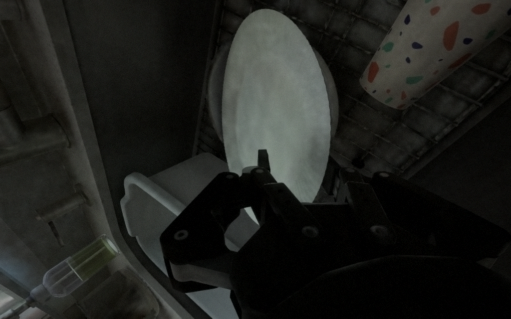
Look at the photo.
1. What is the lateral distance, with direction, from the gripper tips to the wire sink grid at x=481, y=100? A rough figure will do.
right: 21 cm
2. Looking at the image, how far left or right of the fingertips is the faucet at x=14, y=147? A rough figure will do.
left: 33 cm
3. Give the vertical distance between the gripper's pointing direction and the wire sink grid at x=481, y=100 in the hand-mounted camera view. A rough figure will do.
up: 4 cm
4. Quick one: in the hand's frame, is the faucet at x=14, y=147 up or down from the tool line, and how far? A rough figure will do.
down: 2 cm
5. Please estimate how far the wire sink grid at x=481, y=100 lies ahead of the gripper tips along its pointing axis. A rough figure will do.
6 cm
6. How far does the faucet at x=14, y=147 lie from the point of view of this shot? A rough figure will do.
25 cm
